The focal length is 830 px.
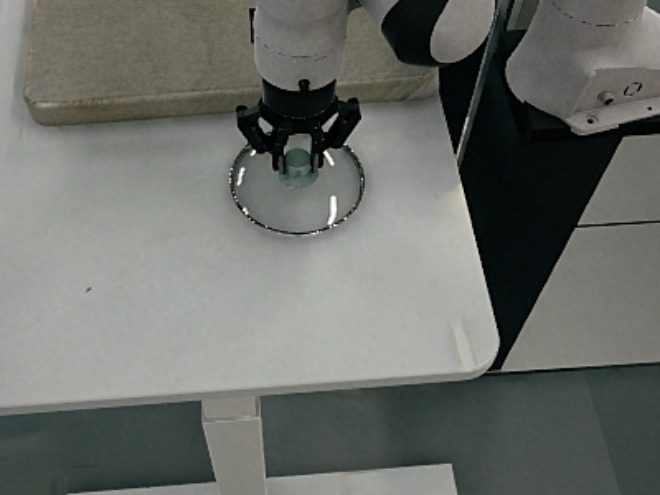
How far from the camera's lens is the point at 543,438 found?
1.652 m

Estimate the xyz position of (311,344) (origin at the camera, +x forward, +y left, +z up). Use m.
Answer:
(0.877, 0.021, -0.101)

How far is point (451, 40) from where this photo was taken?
0.682m

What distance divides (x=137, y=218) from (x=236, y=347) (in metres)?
0.203

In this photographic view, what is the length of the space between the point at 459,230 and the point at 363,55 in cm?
25.8

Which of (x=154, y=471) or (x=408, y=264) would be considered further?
(x=154, y=471)

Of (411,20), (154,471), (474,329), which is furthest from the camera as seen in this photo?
(154,471)

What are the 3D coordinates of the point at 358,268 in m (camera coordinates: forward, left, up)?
(0.928, -0.031, -0.023)

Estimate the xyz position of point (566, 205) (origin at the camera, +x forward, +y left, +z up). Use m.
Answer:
(1.197, -0.334, 0.060)

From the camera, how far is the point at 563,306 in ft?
5.853

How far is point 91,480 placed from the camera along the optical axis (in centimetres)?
156.2

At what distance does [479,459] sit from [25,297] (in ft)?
3.346

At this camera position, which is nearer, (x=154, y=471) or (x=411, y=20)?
(x=411, y=20)

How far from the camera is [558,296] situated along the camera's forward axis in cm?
179.6

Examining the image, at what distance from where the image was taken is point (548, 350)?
1.728m

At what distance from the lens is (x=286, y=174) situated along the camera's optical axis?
950mm

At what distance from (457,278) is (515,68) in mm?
297

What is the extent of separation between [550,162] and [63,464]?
1.068 metres

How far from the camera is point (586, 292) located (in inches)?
70.99

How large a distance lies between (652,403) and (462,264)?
952mm

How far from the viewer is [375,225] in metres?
0.959

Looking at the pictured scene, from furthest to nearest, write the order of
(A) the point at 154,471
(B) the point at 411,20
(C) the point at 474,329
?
(A) the point at 154,471 > (C) the point at 474,329 > (B) the point at 411,20
